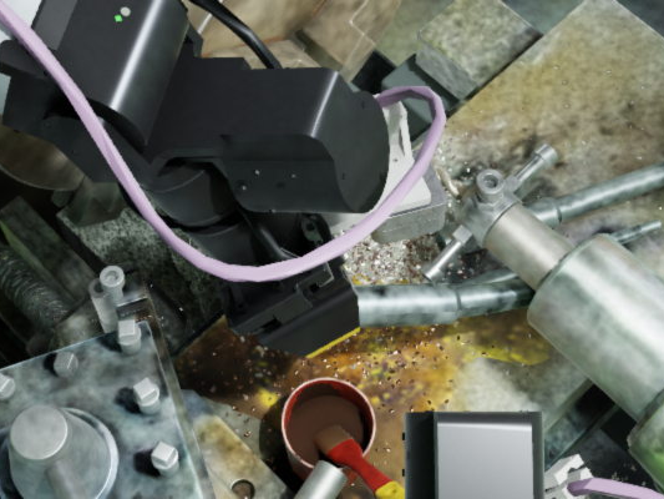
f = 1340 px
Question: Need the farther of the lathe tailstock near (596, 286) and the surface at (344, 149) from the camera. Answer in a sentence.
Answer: When the lathe tailstock near (596, 286) and the surface at (344, 149) are compared by camera distance, the farther is the lathe tailstock near (596, 286).

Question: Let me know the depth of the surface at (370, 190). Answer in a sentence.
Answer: The surface at (370, 190) has a depth from the camera of 627 millimetres.

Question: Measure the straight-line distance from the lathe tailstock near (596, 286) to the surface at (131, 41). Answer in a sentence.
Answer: The estimated distance from the surface at (131, 41) to the lathe tailstock near (596, 286) is 326 millimetres.

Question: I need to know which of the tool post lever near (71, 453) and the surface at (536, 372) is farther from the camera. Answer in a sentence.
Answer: In this photo, of the tool post lever near (71, 453) and the surface at (536, 372), the more distant one is the surface at (536, 372).

